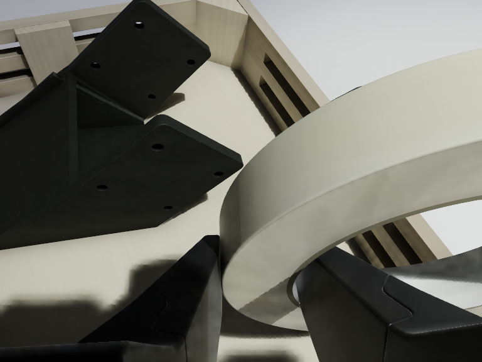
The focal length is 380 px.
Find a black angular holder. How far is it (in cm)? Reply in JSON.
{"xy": [135, 178], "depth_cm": 17.6}
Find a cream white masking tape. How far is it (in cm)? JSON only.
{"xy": [340, 155], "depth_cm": 6.2}
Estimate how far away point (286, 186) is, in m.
0.068
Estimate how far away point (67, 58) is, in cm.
25.2
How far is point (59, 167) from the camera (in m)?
0.188
